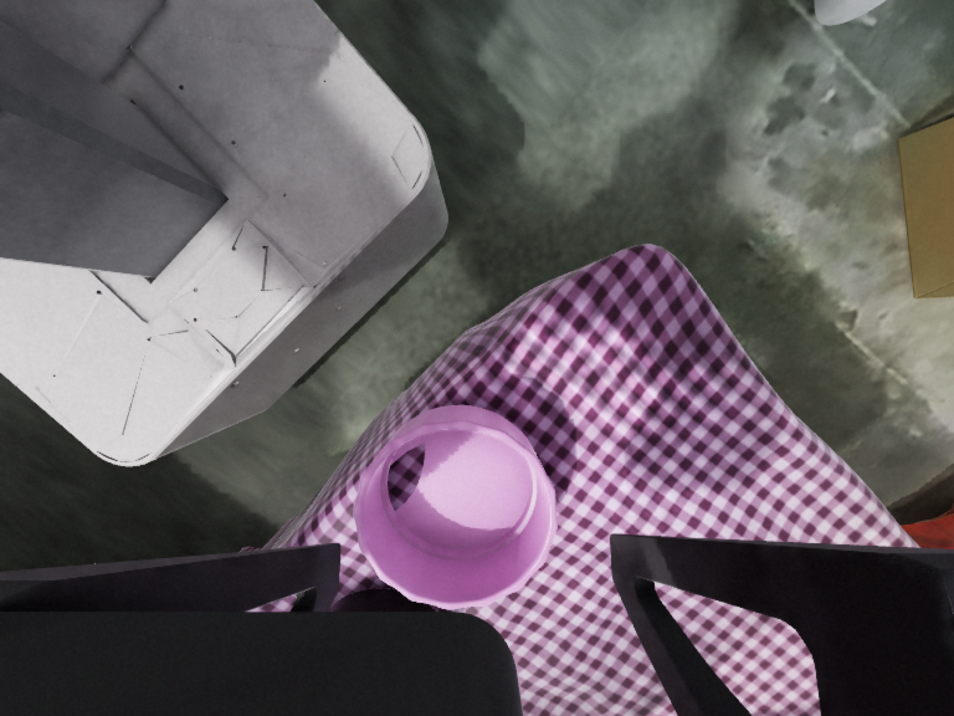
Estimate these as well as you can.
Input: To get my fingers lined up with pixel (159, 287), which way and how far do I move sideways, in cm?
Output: Close to 33 cm left.
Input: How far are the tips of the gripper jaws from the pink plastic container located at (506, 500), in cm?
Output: That's about 3 cm.
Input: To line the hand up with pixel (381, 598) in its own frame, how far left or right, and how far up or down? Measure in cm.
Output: It's 4 cm left and 3 cm down in the gripper's frame.
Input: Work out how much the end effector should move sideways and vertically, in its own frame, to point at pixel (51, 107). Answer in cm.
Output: It's 25 cm left and 22 cm up.
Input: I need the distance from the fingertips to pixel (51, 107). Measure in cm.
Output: About 34 cm straight-line.
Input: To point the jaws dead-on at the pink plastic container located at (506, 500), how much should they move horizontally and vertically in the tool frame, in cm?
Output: You'd move 1 cm right and 1 cm up.
